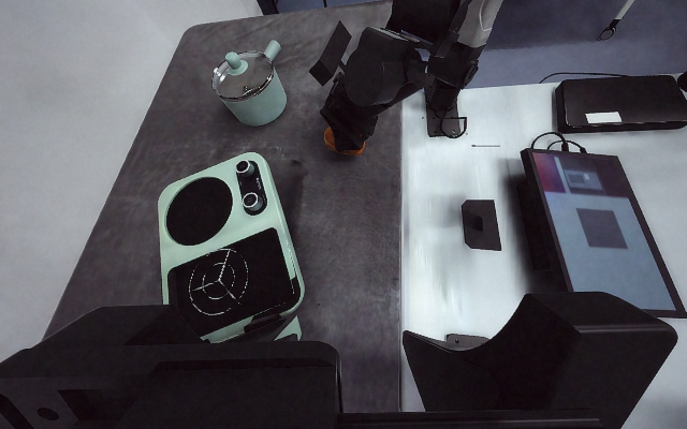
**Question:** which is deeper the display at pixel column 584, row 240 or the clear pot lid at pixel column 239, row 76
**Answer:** clear pot lid

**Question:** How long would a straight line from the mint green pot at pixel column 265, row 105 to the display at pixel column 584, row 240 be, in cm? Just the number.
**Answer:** 67.9

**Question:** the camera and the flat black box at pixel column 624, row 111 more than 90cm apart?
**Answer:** No

